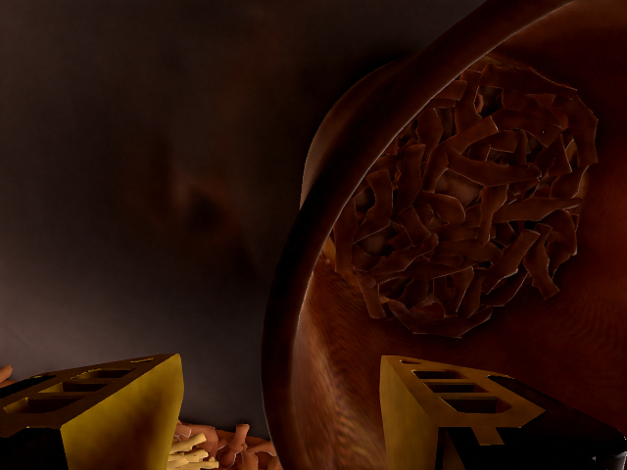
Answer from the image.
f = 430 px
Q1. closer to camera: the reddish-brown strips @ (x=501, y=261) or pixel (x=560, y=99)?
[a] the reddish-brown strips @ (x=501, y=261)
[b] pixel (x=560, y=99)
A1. [b]

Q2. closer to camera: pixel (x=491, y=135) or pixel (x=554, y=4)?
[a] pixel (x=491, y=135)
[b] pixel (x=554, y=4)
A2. [b]

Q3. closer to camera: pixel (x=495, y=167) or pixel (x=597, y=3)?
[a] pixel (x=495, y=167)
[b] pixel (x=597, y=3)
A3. [b]

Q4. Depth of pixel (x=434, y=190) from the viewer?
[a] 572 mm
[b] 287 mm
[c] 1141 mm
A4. [b]

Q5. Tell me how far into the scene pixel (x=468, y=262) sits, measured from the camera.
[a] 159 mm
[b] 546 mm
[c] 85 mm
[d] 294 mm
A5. [d]

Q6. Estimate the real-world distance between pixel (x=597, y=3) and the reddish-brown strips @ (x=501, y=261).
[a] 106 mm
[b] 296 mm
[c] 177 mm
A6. [c]

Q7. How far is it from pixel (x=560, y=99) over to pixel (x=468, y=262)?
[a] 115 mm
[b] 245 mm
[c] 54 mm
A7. [a]

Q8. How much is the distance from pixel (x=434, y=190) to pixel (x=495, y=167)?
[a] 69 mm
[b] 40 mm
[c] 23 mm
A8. [b]

